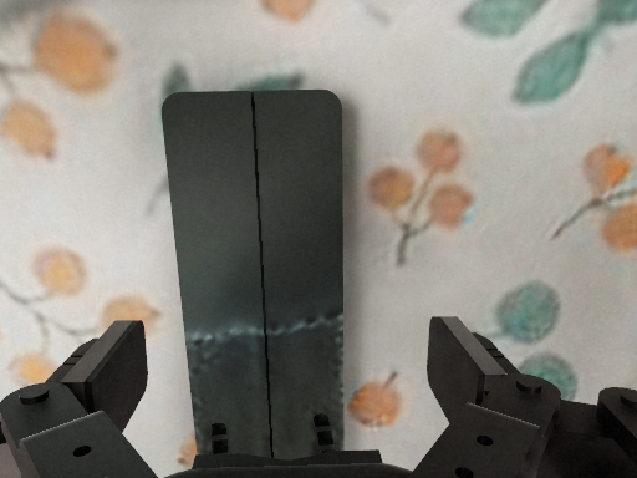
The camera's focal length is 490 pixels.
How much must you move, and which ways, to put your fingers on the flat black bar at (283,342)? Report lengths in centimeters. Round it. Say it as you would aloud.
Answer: zero centimetres left, two centimetres down, four centimetres forward
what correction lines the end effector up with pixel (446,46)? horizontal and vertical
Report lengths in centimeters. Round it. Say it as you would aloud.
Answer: six centimetres right, nine centimetres up
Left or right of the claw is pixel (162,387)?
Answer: left
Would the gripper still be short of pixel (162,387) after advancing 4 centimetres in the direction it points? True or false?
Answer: true
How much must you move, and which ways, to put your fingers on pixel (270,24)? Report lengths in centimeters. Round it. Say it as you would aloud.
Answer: one centimetre left, ten centimetres up, five centimetres forward
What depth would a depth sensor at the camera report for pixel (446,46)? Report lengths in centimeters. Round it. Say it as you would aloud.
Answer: eighteen centimetres
